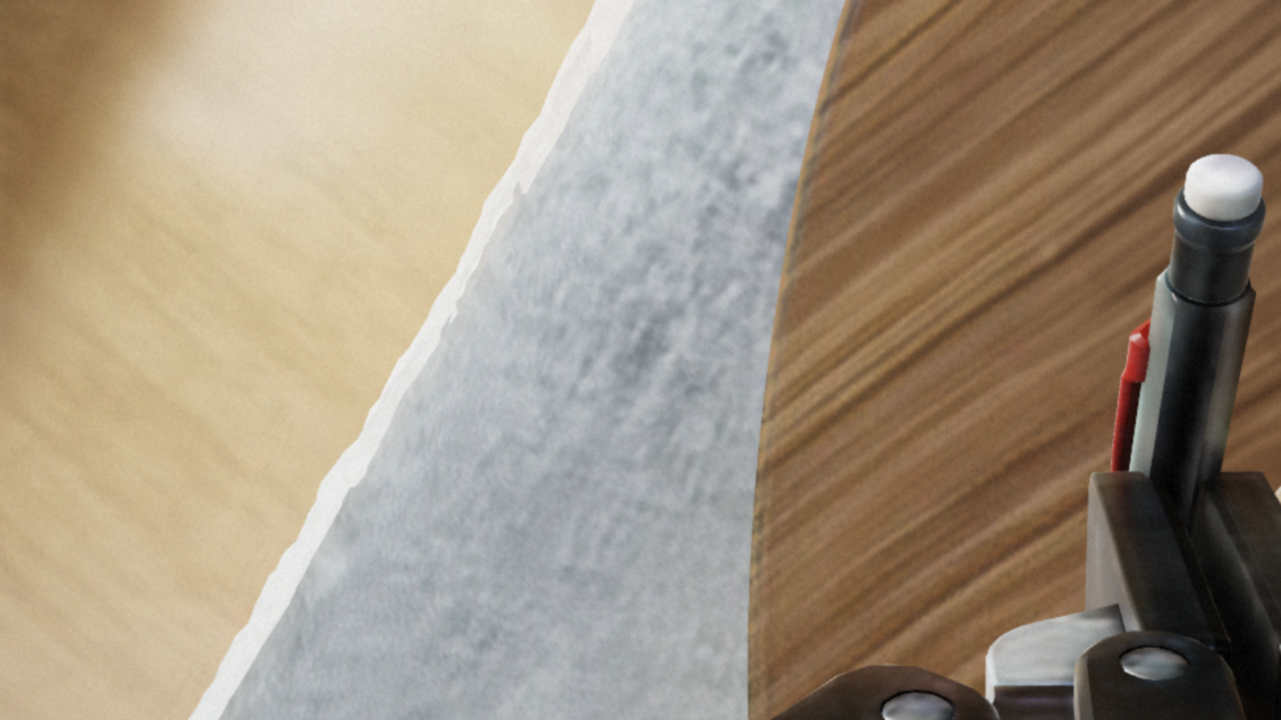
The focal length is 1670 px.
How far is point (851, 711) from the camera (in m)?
0.120
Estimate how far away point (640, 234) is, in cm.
95.1
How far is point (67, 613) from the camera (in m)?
1.740
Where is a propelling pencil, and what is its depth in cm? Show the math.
Location: (1190, 311)
Edges: (1133, 331), (1243, 353)
Apparent size = √((1243 - 1133)² + (353 - 331)²) = 112 px
Physical size ≈ 1.0 cm
Depth = focal length × physical size / apparent size = 1670 × 1.0 / 112 = 14.9 cm
